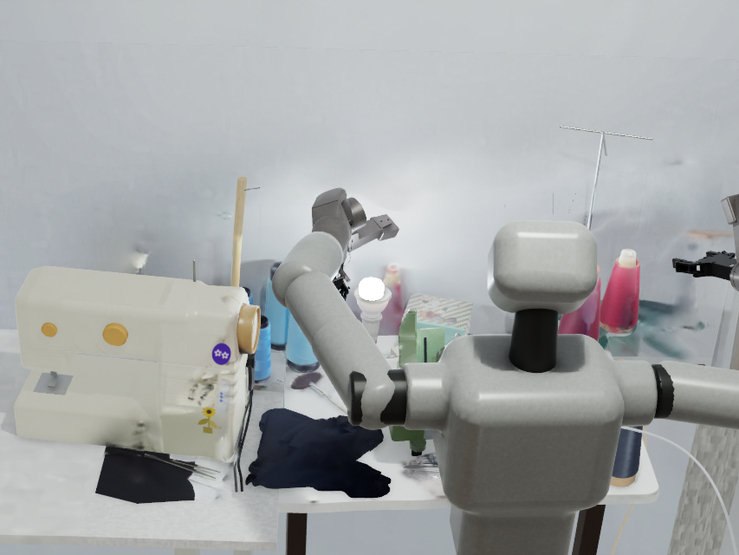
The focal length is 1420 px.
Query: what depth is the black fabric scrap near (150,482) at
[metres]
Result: About 2.57 m
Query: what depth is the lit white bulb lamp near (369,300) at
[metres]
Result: About 2.71 m
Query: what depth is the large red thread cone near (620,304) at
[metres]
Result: About 2.82 m
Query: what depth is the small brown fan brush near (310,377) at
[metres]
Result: About 2.85 m
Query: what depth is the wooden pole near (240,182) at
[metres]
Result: About 2.63 m
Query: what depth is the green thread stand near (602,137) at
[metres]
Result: About 2.69 m
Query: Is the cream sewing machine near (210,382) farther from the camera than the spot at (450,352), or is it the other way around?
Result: The cream sewing machine near (210,382)
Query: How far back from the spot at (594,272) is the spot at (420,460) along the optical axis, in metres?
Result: About 0.63 m
